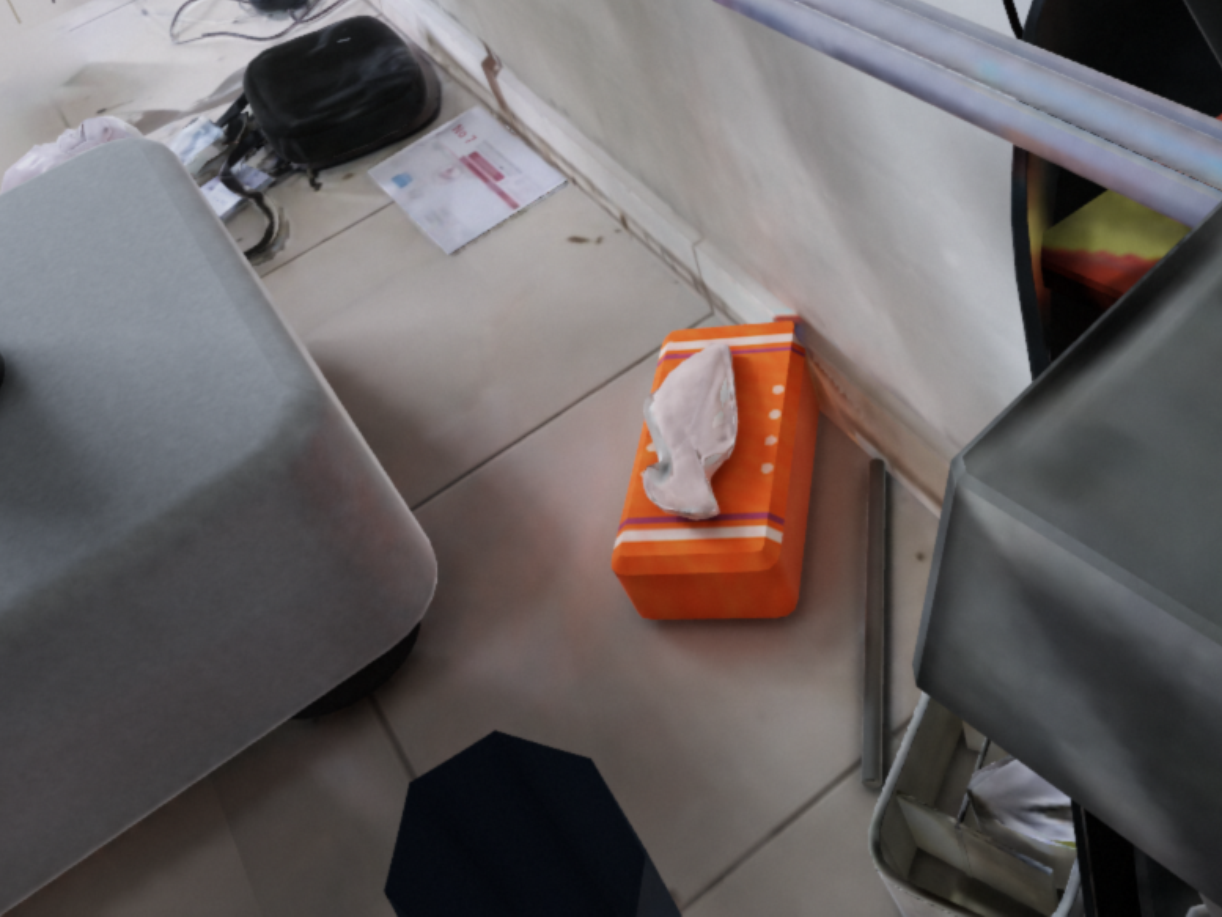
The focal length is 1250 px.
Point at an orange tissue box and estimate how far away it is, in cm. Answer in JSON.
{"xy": [702, 521], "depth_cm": 84.7}
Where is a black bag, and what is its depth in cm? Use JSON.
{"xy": [340, 98], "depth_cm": 141.1}
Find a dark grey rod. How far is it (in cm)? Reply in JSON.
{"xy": [873, 774], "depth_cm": 76.5}
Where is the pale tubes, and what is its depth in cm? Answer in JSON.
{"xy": [930, 32], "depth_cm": 25.7}
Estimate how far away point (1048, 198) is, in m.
0.279
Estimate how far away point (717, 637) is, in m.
0.871
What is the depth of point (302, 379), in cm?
77.7
